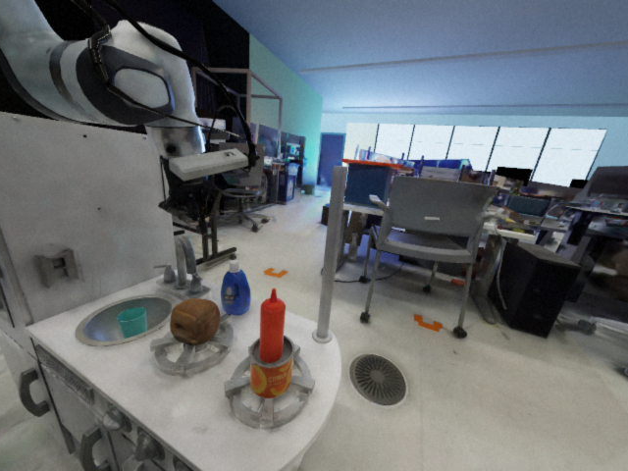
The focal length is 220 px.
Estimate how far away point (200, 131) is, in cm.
41.0
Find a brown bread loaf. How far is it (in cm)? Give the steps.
Location: (193, 327)
Opposite edges: (195, 298), (195, 345)
Apparent size = 345 - 298 = 47 px
Physical size ≈ 7.9 cm
Distance from the camera = focal length · physical size / apparent size = 220 · 7.9 / 47 = 37.0 cm
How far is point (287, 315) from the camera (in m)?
0.53
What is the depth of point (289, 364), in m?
0.32
